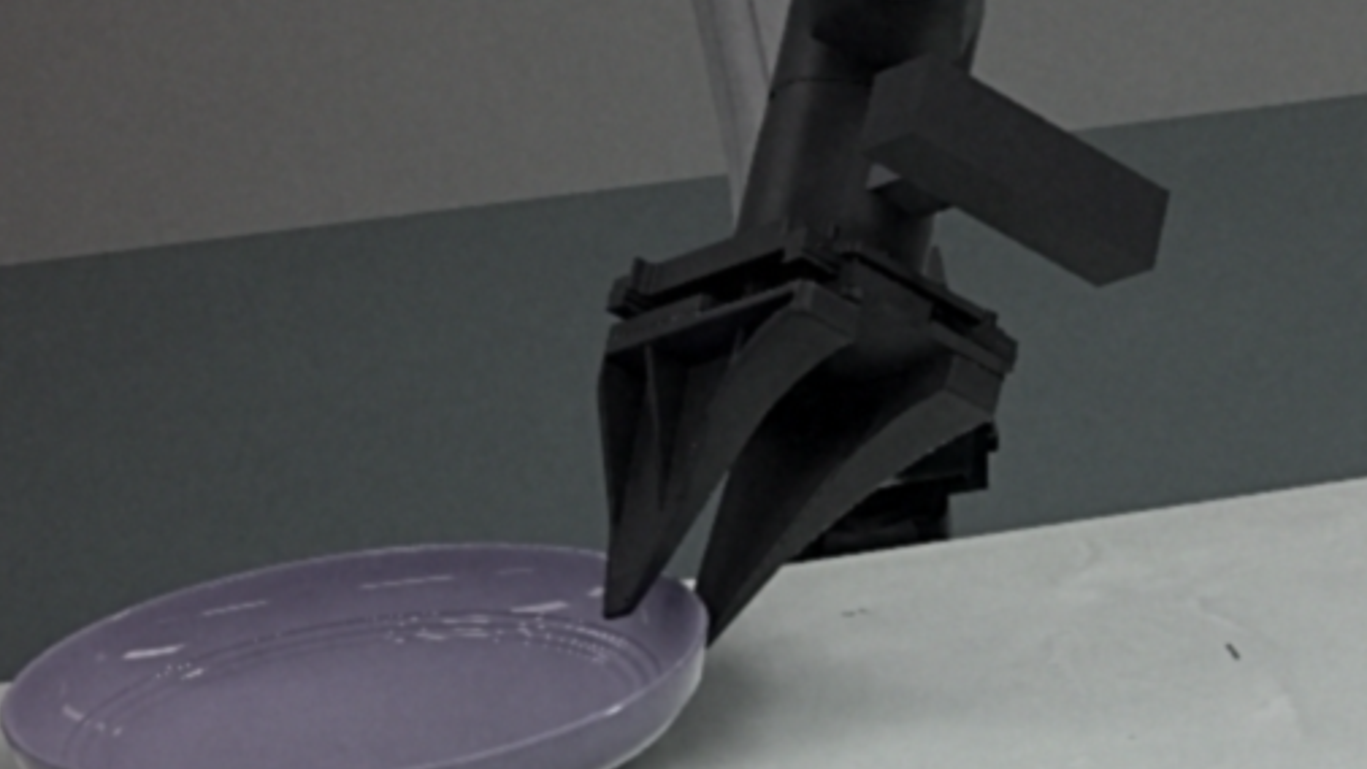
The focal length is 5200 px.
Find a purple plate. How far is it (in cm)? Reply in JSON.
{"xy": [307, 678], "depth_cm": 153.4}
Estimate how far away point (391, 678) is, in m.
1.53
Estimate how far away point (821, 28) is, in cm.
148.9
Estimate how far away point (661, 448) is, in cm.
150.8
